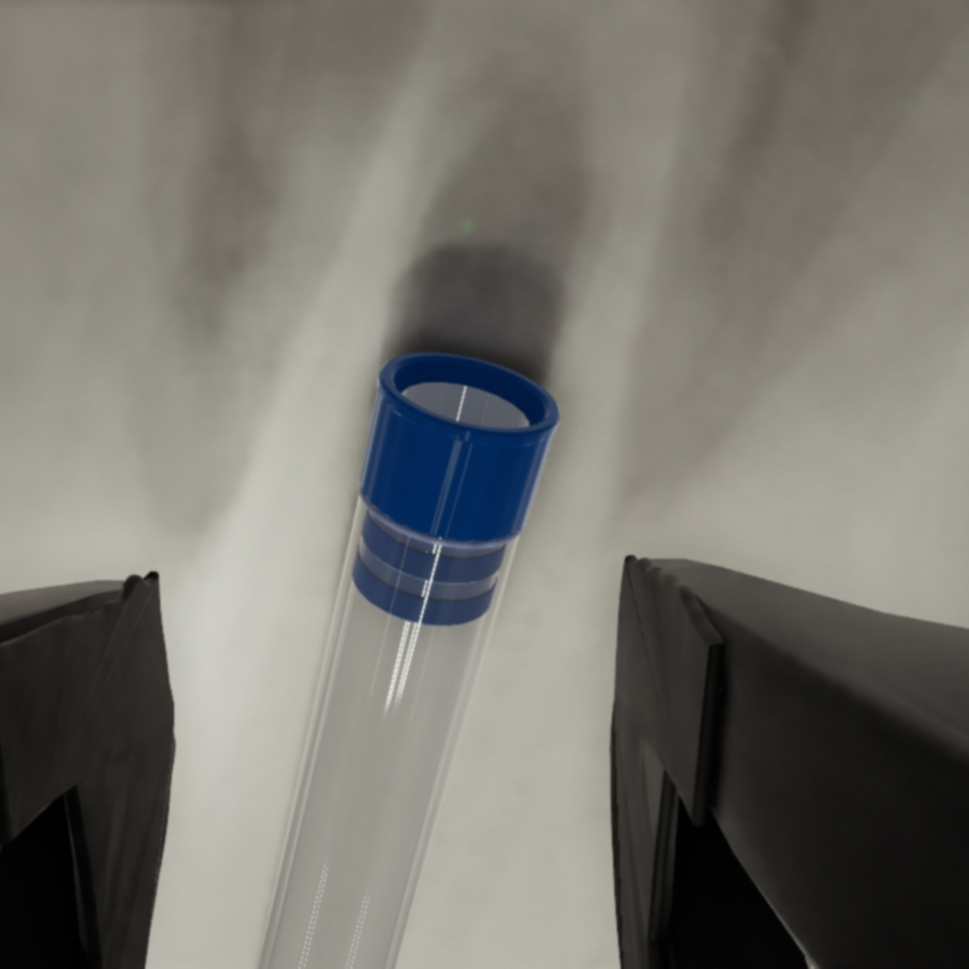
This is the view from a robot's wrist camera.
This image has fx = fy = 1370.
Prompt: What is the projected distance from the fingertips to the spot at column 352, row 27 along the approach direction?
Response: Looks like 0.012 m.

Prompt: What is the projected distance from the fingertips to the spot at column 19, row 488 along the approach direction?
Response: Looks like 0.013 m.

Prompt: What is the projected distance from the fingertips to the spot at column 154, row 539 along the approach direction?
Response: Looks like 0.014 m.

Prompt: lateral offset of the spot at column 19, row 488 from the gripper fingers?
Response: 0.029 m left, more or less.

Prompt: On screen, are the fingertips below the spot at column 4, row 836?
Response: No.

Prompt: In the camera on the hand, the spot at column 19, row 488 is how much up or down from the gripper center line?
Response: Estimate: 0.008 m up.

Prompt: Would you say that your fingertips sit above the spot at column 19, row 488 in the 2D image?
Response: No.

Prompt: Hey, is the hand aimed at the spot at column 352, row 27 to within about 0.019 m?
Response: No

